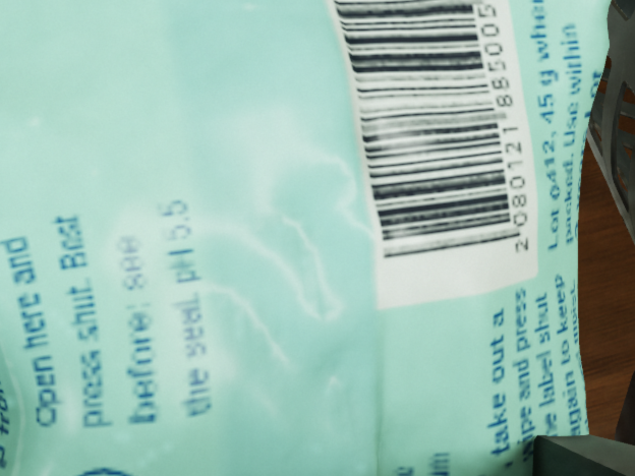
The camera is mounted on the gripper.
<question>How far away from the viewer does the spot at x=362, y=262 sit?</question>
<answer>7.2 cm.</answer>
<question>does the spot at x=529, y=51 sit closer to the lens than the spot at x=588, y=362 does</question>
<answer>Yes</answer>
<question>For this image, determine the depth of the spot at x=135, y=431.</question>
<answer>Maybe 6.7 cm.</answer>
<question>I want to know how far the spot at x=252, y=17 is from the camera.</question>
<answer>Around 7.5 cm.</answer>
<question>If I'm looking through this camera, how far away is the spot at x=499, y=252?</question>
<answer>7.8 cm, roughly.</answer>
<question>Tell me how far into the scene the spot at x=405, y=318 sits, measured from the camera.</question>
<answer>It's 7.4 cm away.</answer>
